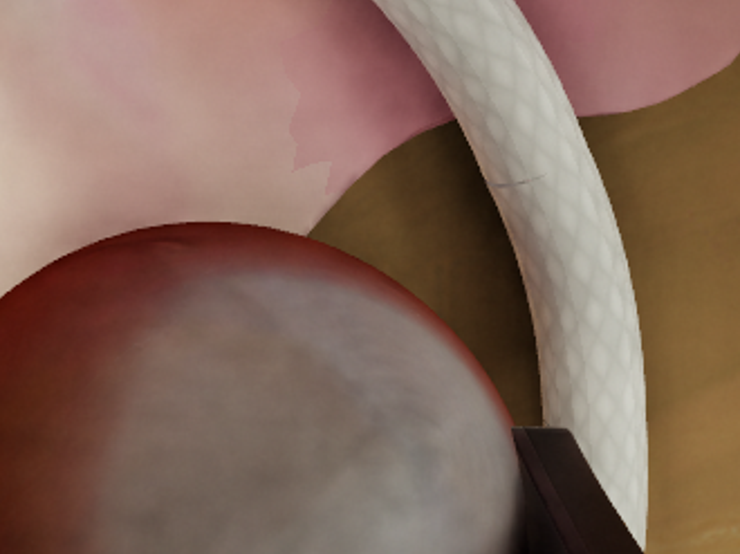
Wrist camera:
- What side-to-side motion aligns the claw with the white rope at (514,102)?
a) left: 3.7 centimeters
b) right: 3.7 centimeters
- b) right: 3.7 centimeters
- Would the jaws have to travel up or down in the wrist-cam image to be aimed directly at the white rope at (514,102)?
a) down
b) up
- b) up
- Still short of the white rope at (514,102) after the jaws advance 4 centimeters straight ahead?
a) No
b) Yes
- a) No
